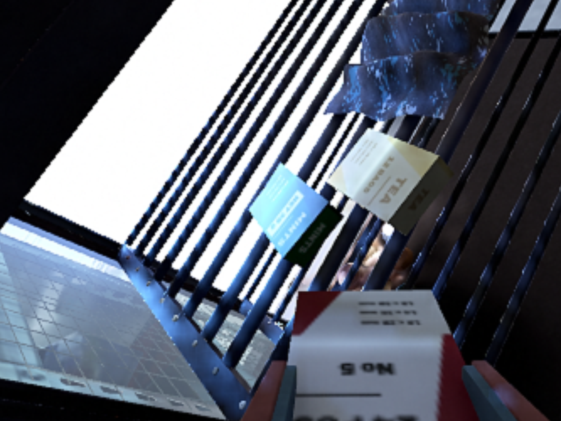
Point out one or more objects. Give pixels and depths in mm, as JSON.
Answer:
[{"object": "wavy cloth", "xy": [440, 34], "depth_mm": 333}, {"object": "tea box", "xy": [391, 186], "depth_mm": 287}]

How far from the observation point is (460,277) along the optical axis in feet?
2.516

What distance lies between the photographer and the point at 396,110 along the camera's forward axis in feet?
1.149

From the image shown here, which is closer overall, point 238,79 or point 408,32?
point 408,32

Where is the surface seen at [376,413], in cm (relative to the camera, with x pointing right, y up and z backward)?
(2.5, -5.2, -11.2)

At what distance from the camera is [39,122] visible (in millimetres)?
125

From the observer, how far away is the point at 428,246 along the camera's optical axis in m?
0.573

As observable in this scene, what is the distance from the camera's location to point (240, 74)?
0.696m

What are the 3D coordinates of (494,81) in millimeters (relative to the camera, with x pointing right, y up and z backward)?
(492, 295, -914)

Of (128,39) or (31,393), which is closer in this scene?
(128,39)

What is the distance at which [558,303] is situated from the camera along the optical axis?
64.0 cm

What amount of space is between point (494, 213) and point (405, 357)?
746 mm

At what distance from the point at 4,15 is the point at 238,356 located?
0.300 metres

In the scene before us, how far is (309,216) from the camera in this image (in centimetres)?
34.1

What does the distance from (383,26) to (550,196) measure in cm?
53.4

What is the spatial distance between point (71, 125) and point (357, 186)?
218 mm

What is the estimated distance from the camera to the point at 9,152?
0.123m

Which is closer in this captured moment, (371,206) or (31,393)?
(31,393)
